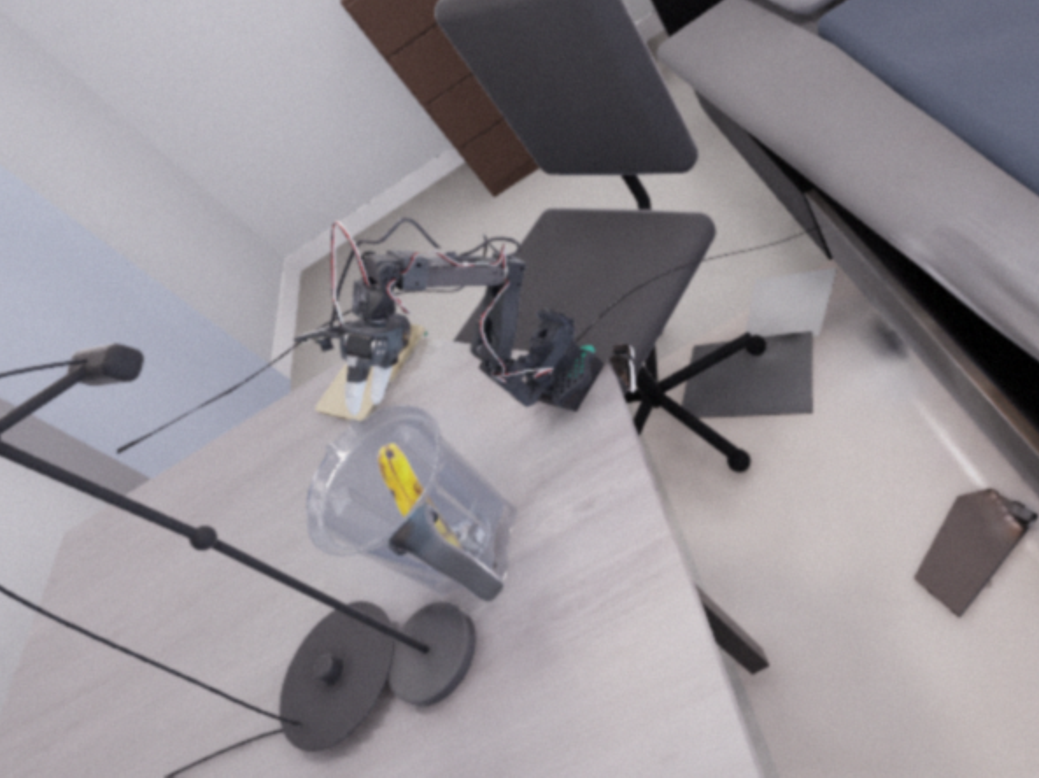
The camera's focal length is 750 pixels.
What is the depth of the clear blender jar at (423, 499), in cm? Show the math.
Physical span ≈ 24.1 cm
Edges: (322, 461), (511, 532)
Span in pixels = sqrt((511 - 322)^2 + (532 - 461)^2) = 202 px
Depth = focal length * physical span / span in pixels = 750 * 24.1 / 202 = 89.5 cm
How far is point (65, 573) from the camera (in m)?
1.407
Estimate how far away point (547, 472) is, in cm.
97.2
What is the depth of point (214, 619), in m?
1.118
